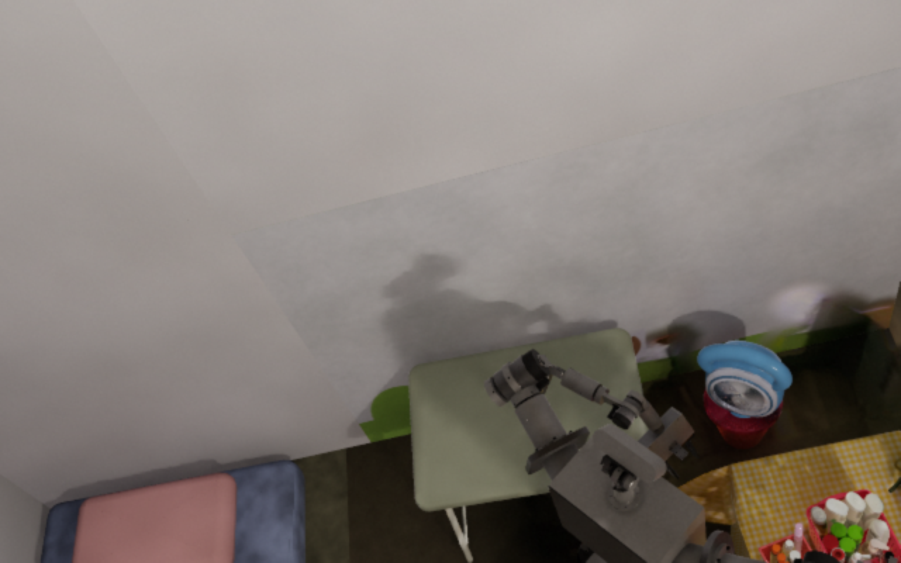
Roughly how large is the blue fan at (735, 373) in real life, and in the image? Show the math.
Physical span ~ 29.8 cm
Edges: (698, 353), (782, 399)
Span in pixels = sqrt((782 - 698)**2 + (399 - 353)**2) = 96 px
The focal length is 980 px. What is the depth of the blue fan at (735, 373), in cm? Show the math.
Distance = focal length * physical span / span in pixels = 980 * 29.8 / 96 = 304.2 cm
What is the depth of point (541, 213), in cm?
278.2
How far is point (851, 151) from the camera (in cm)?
273.2
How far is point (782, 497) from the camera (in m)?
2.851
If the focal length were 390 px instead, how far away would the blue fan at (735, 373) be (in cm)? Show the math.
Distance = focal length * physical span / span in pixels = 390 * 29.8 / 96 = 121.1 cm
